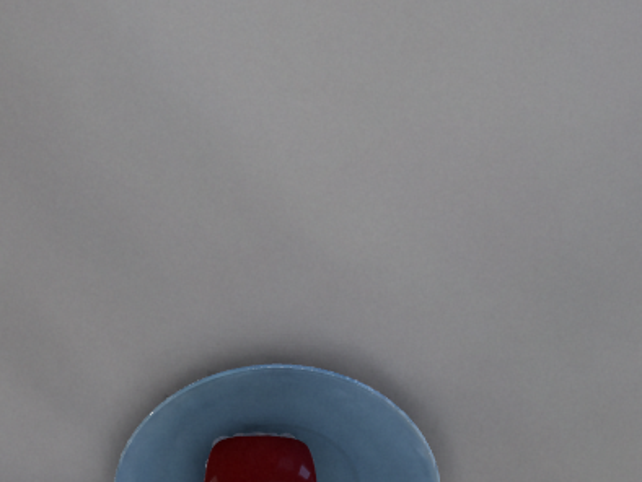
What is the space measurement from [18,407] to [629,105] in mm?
174

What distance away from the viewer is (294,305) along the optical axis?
0.386 feet

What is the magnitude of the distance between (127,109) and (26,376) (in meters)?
0.08

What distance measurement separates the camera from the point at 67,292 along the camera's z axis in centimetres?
11.0

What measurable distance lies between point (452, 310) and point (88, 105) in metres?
0.10

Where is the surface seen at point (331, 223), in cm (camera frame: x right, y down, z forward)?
(0.1, -0.3, 11.5)

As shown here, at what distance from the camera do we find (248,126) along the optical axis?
0.11 metres

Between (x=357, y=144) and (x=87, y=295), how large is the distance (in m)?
0.08

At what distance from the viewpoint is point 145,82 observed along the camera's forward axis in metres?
0.10

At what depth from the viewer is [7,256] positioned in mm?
106

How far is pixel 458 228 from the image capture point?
4.68 inches

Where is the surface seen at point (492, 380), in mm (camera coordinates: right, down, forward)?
(47, 41, 128)

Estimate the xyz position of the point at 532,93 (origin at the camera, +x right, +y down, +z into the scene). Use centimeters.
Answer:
(4.6, -3.1, 11.5)

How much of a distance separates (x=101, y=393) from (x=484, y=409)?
0.11 meters

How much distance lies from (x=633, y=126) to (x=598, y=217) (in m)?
0.02

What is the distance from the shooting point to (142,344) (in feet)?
0.38

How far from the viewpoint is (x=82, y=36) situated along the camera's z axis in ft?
0.33

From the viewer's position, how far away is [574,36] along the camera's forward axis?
11.4 cm
